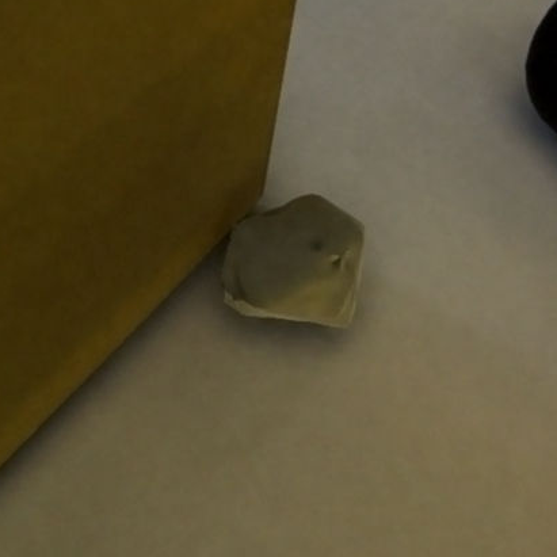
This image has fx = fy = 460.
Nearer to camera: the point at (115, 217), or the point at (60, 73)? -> Closer: the point at (60, 73)
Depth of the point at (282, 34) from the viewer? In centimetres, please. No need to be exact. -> I'd say 11 cm.
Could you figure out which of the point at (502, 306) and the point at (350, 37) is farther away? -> I think the point at (350, 37).
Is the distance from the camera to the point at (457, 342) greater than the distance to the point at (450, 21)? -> No.
